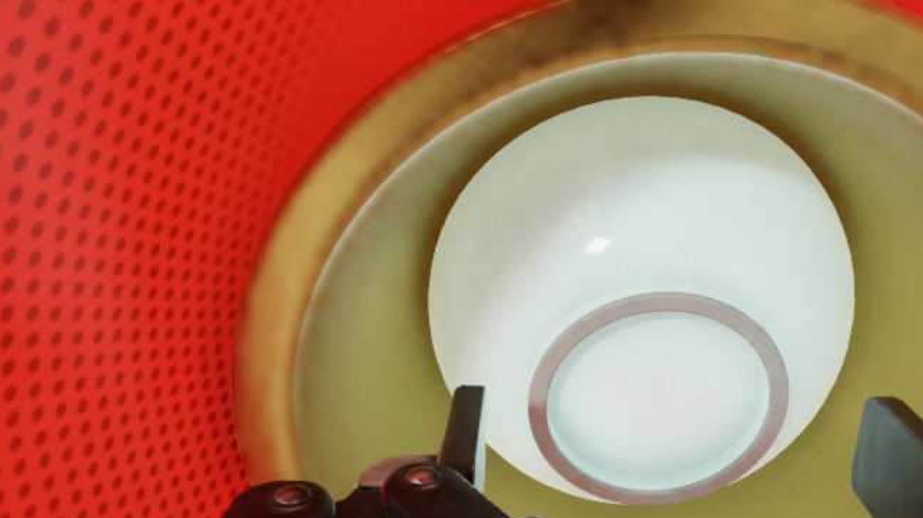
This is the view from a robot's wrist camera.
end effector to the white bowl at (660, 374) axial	2.4 cm
